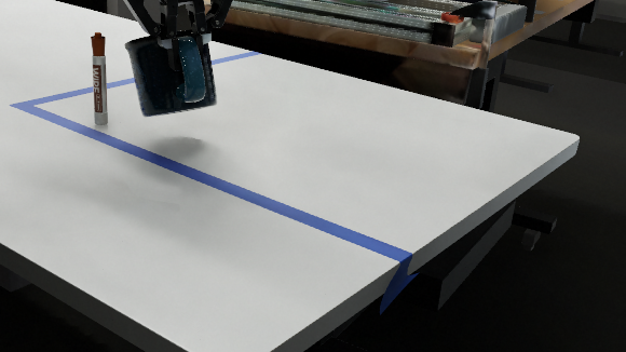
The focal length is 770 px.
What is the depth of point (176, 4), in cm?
85.1
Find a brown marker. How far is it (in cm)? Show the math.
Pixel: (99, 84)
Opposite edges: (98, 56), (101, 125)
Size in pixels = sqrt((101 - 98)^2 + (125 - 56)^2) = 69 px
Actual size: about 9.2 cm
Distance from the camera = focal length * actual size / size in pixels = 770 * 9.2 / 69 = 102.7 cm
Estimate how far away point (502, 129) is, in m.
1.116
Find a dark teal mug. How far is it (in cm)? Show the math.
Pixel: (169, 90)
Opposite edges: (133, 79), (212, 66)
Size in pixels = sqrt((212 - 133)^2 + (79 - 66)^2) = 80 px
Actual size: about 9.7 cm
Distance from the camera = focal length * actual size / size in pixels = 770 * 9.7 / 80 = 93.4 cm
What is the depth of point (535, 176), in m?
0.988
